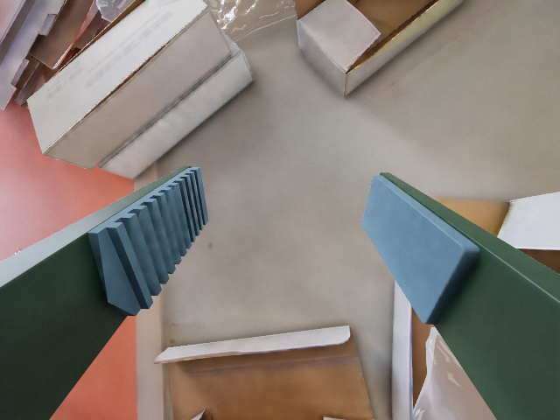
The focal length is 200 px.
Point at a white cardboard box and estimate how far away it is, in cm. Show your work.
Position in the image: (146, 141)
Edges: (126, 177), (241, 50)
Span in pixels = sqrt((241 - 126)^2 + (177 - 50)^2) = 171 px
Physical span ≈ 21.9 cm
Distance from the camera = focal length * physical span / span in pixels = 200 * 21.9 / 171 = 25.6 cm
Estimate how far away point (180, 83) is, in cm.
22.4
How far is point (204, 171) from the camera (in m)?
0.270
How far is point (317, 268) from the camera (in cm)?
22.6
